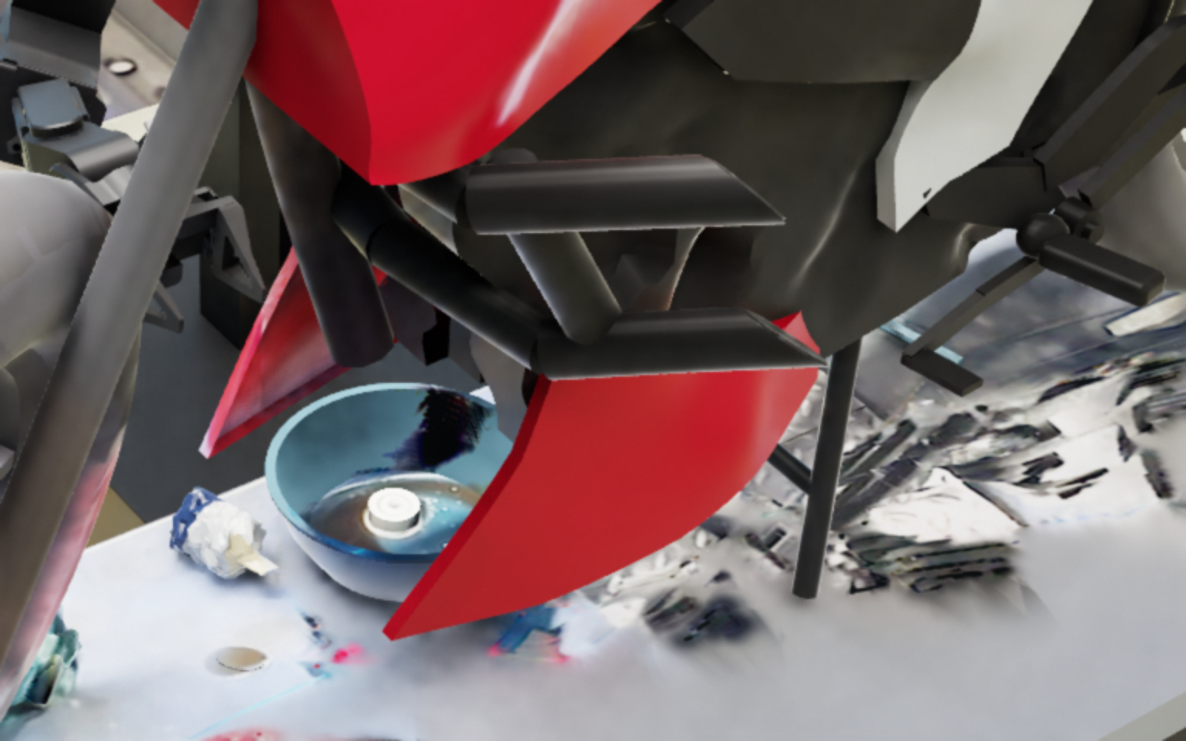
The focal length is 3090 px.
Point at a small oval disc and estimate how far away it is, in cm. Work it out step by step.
Position in the image: (230, 659)
Edge pixels: (216, 654), (263, 662)
Apparent size = √((263 - 216)² + (662 - 654)²) = 48 px
Real size ≈ 3.7 cm
Distance = focal length · real size / apparent size = 3090 · 3.7 / 48 = 238.2 cm
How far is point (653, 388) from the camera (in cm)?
210.2
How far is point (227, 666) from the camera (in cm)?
236.1
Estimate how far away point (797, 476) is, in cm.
242.9
